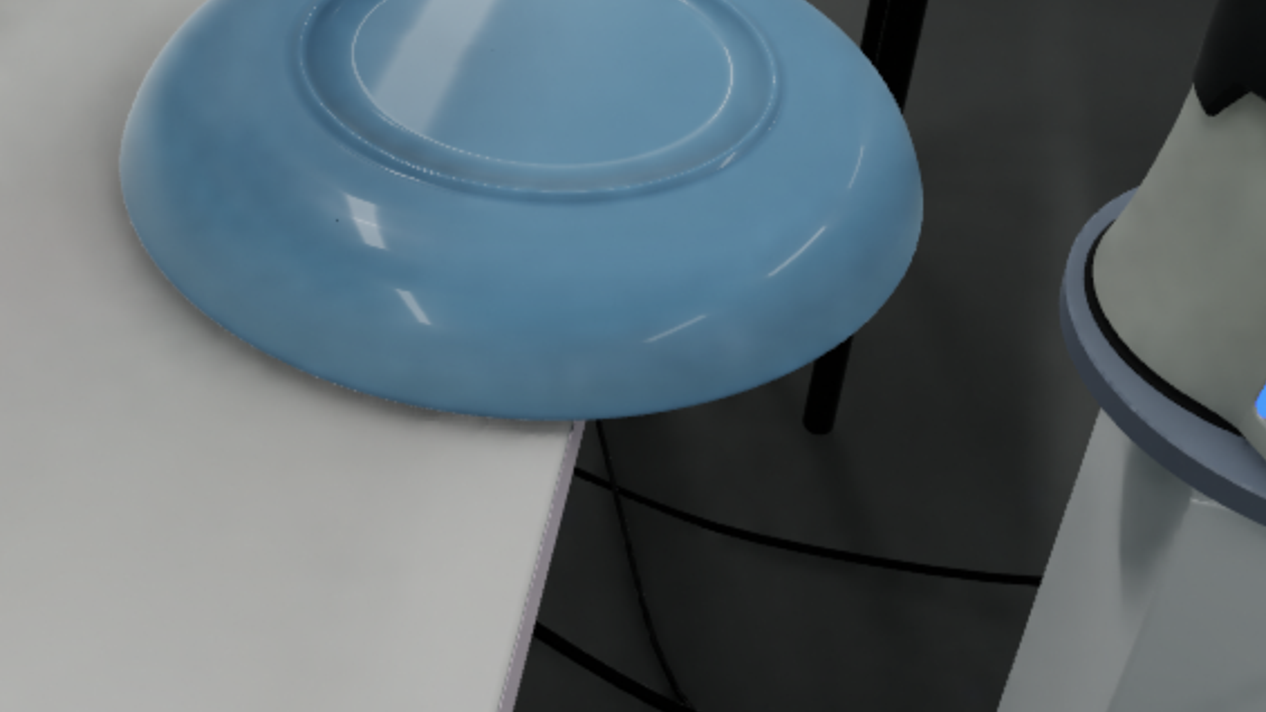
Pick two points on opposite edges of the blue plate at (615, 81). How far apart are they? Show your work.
True size: about 18.6 cm
Opposite edges: (121, 147), (920, 185)
Apparent size = sqrt((920 - 121)^2 + (185 - 147)^2) = 800 px
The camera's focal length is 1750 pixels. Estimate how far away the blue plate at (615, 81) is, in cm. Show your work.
Distance from the camera = focal length * true size / apparent size = 1750 * 18.6 / 800 = 40.7 cm
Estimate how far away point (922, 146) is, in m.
1.86
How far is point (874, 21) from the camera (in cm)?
169.4
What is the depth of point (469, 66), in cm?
41.9
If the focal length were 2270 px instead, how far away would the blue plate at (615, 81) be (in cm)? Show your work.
Distance from the camera = focal length * true size / apparent size = 2270 * 18.6 / 800 = 52.8 cm
